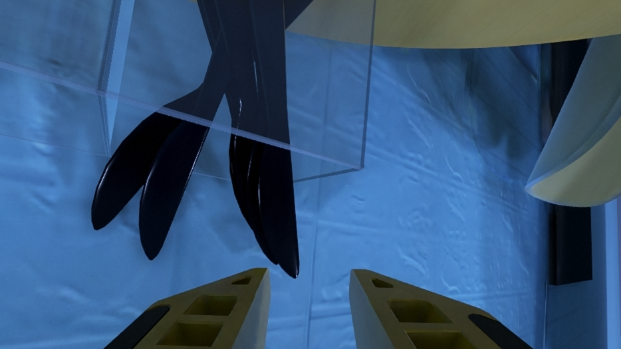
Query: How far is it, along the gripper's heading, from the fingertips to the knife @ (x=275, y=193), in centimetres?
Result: Roughly 3.8 centimetres ahead of the tips.
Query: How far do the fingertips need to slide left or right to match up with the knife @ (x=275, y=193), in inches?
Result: Around 0.6 inches to the left.
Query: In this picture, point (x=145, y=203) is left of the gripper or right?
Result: From what I can see, left.
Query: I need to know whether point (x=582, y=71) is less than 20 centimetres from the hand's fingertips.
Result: no
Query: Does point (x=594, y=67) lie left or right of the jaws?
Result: Looks like right.
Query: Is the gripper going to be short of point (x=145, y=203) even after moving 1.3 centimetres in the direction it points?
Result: yes
